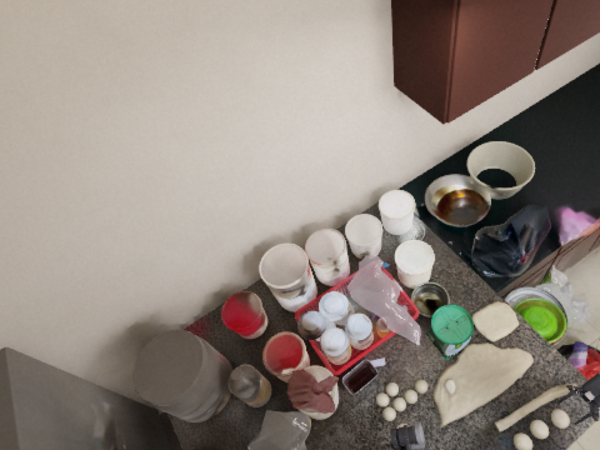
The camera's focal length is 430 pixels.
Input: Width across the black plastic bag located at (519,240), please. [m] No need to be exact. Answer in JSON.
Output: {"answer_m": 0.2}
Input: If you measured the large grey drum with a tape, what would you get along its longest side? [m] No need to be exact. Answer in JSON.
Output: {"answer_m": 0.4}
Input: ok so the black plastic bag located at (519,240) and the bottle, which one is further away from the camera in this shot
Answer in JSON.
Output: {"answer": "black plastic bag"}
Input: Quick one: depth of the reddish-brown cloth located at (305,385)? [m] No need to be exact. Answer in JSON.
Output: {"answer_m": 1.6}
